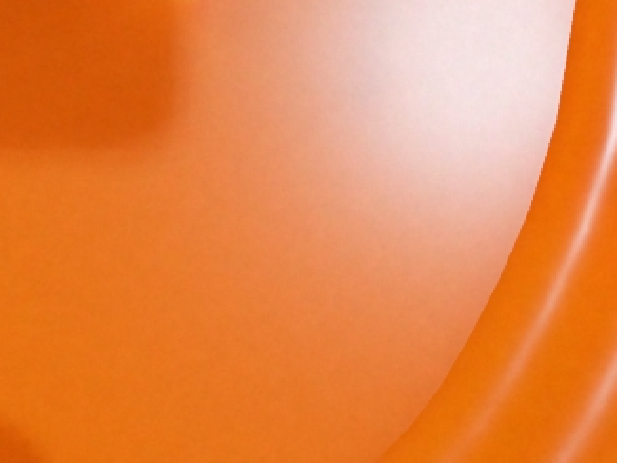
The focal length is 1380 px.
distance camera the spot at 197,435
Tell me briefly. Roughly 0.102 m from the viewpoint.
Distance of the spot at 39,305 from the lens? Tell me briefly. 0.102 m.
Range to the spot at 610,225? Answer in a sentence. It's roughly 0.100 m from the lens.
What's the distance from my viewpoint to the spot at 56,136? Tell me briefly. Looks like 0.101 m.
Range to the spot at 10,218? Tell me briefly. 0.101 m or so.
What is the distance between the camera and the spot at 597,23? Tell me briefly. Depth: 0.100 m.
